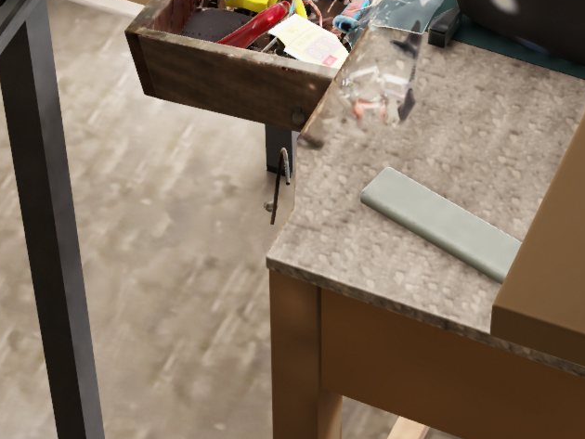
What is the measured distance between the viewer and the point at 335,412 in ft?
7.16

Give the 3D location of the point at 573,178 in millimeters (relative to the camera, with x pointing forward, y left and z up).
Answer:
(998, -127, 18)

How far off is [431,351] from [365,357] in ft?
0.25

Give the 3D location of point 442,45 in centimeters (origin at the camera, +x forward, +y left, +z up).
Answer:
(209.2, -14.2, 16.4)

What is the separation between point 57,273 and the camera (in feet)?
8.11

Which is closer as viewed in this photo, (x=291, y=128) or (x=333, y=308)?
(x=333, y=308)

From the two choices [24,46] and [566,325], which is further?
[24,46]

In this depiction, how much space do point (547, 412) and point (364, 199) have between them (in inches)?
9.79

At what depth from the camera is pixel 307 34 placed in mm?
2256

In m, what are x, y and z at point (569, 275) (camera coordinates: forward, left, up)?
(0.961, -0.120, -0.024)

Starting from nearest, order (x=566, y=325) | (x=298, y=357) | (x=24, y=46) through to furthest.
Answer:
(x=566, y=325)
(x=298, y=357)
(x=24, y=46)

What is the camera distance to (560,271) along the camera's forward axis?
0.96 meters

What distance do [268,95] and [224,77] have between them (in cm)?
5.2

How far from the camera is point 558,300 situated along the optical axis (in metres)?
0.95

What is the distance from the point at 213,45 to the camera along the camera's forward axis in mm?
2243

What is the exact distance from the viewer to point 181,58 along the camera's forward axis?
2270 millimetres

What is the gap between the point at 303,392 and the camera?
2.10 m

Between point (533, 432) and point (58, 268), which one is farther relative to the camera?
point (58, 268)

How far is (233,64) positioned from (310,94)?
0.291 ft

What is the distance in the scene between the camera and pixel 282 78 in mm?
2210

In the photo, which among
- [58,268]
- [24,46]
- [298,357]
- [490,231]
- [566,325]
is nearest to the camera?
[566,325]

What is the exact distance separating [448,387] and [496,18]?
35.7 cm

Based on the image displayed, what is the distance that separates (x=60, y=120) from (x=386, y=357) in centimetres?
52.0
